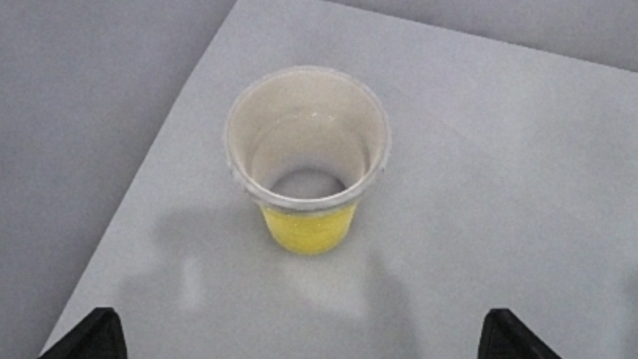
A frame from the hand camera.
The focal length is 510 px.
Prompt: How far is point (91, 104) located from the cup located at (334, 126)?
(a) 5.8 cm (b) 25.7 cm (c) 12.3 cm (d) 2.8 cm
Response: c

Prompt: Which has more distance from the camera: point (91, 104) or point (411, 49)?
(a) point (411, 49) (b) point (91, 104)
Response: a

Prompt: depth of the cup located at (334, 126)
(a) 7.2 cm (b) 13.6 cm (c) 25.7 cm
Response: c

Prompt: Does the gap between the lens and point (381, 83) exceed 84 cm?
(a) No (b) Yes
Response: a

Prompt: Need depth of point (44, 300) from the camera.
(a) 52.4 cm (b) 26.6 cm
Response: b

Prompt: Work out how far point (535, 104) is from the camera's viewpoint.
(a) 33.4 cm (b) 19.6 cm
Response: a

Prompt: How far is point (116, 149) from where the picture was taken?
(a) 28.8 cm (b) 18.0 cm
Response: a

